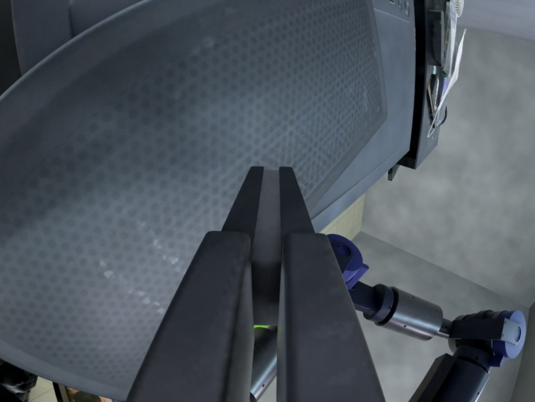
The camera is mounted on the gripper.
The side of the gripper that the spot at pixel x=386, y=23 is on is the right.
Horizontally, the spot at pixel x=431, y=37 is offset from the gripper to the right.
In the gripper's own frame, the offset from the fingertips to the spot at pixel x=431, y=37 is 26.4 centimeters to the right, 14.5 centimeters up and 33.0 centimeters forward.
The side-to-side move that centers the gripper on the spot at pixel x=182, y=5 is 3.3 centimeters to the left.
